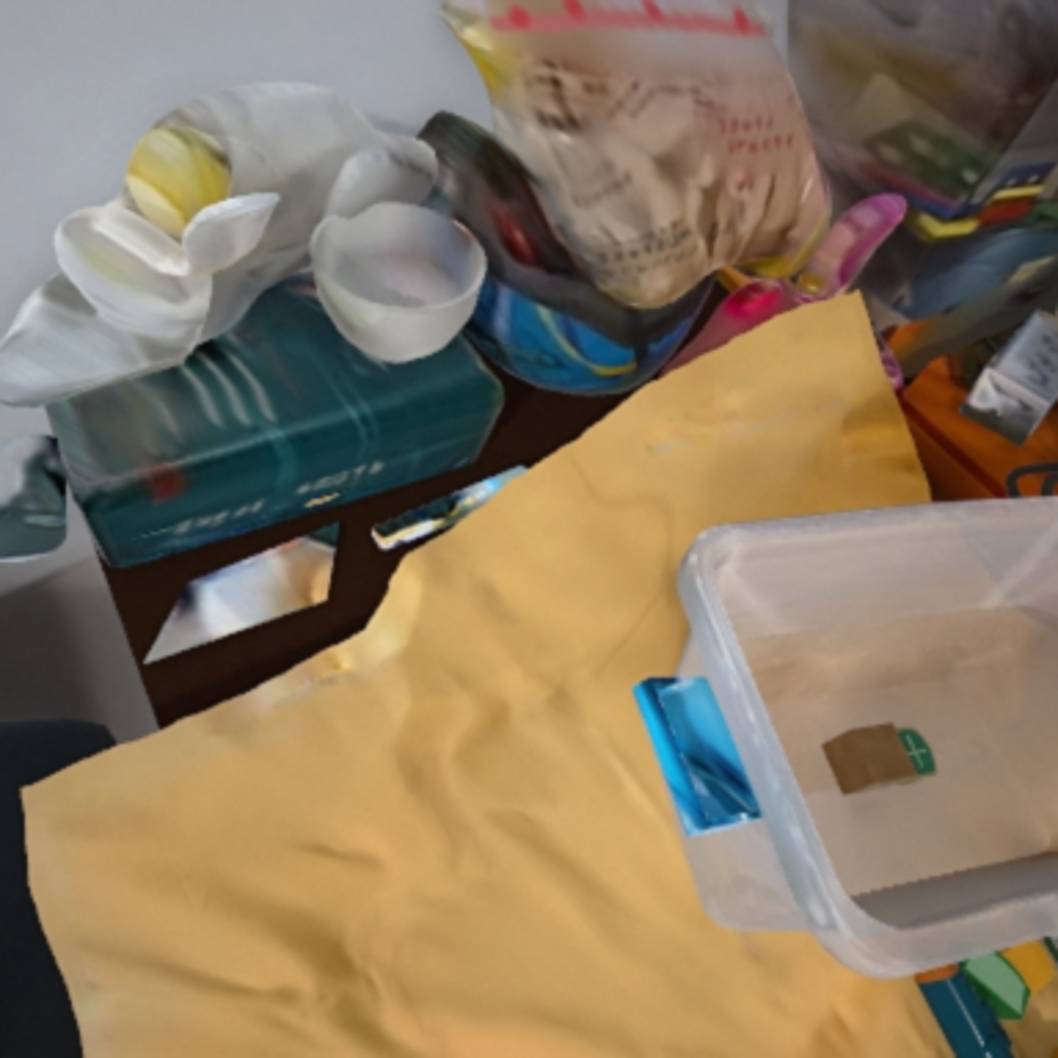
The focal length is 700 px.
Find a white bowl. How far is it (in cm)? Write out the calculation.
Location: (384, 301)
Edges: (320, 302), (484, 256)
Size in pixels = √((484 - 320)² + (302 - 256)²) = 170 px
True size ≈ 10.2 cm
Distance = focal length · true size / size in pixels = 700 · 10.2 / 170 = 42.0 cm
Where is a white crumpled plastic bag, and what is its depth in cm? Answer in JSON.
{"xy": [208, 180], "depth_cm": 31.4}
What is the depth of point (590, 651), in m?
0.424
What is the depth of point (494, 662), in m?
0.402
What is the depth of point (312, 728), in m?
0.352
